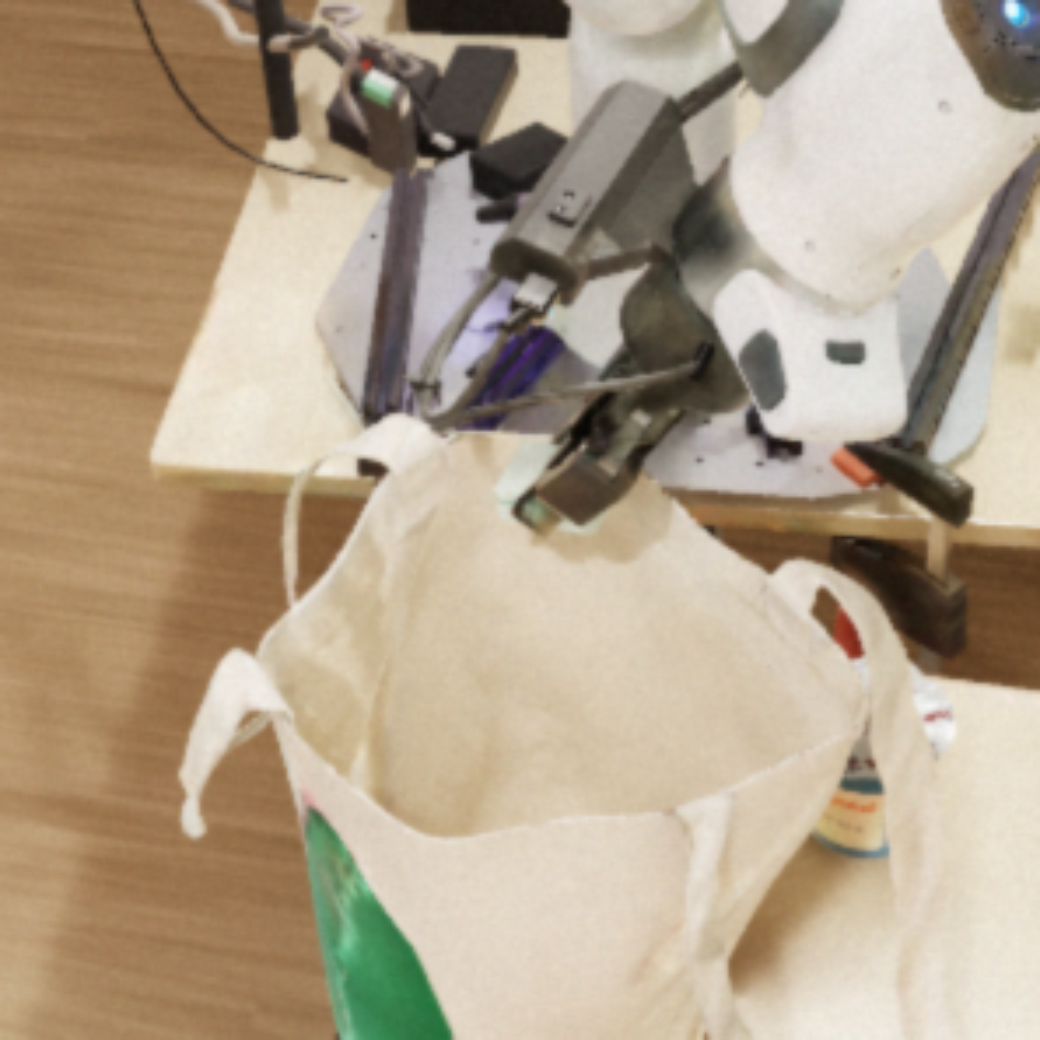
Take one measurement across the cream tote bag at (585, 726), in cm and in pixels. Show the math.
Physical span ≈ 34.6 cm
Edges: (193, 726), (923, 726)
Span in pixels = 923 − 193 = 730 px
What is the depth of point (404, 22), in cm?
215.5
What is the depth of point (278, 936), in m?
2.424
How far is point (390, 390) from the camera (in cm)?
169.0
